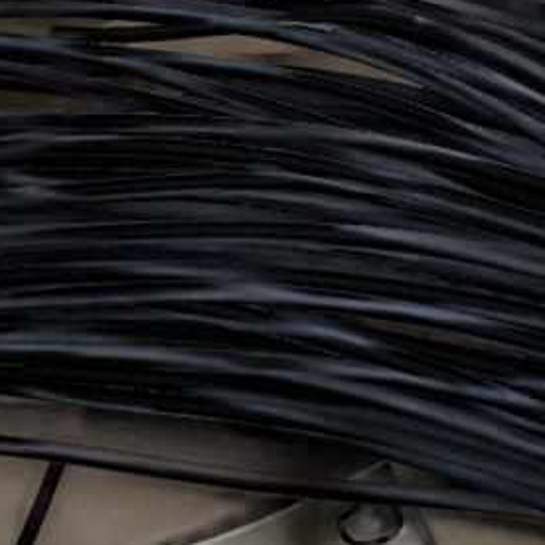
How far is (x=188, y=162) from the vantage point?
150 millimetres

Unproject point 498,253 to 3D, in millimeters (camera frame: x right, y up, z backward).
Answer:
(45, 4, -120)

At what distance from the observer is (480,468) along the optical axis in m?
0.114

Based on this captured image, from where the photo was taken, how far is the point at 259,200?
0.140 metres

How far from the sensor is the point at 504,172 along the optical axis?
0.412 ft

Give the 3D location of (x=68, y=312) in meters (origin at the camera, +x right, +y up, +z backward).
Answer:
(-0.045, -0.009, -0.134)

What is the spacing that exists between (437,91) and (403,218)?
40mm

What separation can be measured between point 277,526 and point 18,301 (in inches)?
3.00

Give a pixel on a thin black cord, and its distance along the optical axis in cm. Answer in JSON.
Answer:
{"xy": [28, 542], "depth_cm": 12.3}

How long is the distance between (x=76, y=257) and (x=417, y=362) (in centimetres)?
8.6

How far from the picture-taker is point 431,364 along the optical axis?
11.8 cm

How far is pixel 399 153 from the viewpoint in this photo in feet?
0.435

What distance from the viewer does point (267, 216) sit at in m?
0.155

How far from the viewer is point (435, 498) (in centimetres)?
12.1

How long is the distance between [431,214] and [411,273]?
0.016 m
